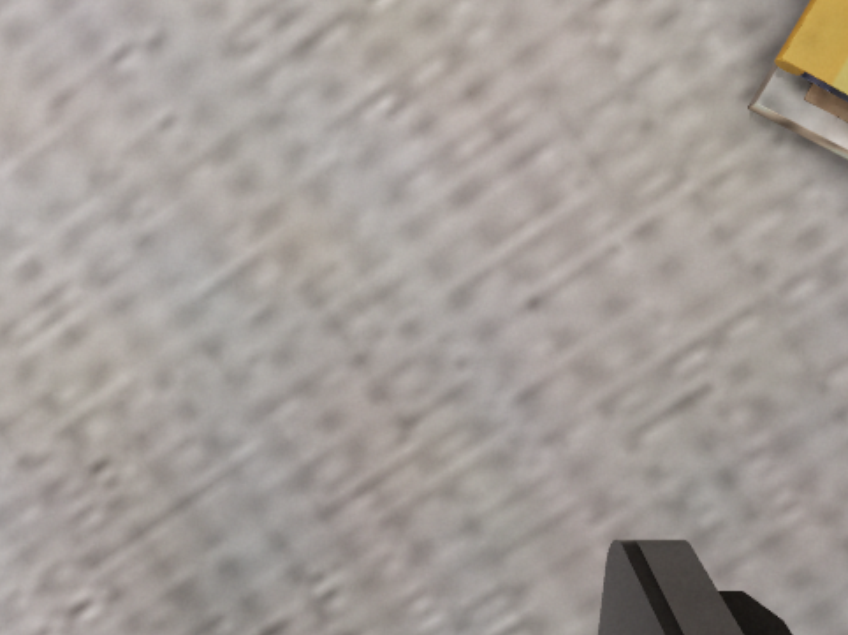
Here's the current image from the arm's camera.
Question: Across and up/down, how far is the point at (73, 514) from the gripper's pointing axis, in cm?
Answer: Left 3.9cm and down 4.5cm

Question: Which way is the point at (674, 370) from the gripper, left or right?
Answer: Right

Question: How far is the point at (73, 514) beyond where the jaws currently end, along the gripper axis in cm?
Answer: About 10.0cm

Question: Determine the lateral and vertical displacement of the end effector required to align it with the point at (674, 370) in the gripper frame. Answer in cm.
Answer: Right 8.1cm and down 1.2cm

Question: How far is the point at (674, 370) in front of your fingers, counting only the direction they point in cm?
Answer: About 9.6cm

